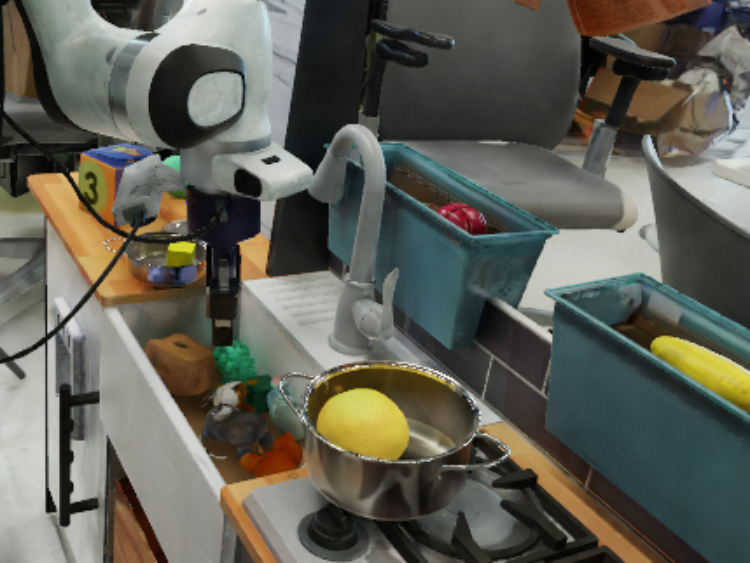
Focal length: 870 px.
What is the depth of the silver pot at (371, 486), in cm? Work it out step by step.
Actual size ≈ 13.0 cm
Edge pixels: (306, 462), (477, 403)
Size in the image = √((477 - 306)² + (462 - 403)²) = 181 px
Distance = focal length × actual size / size in the image = 870 × 13.0 / 181 = 62.5 cm
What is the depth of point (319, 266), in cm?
104.4
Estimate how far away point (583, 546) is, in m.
0.608
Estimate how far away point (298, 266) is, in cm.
103.1
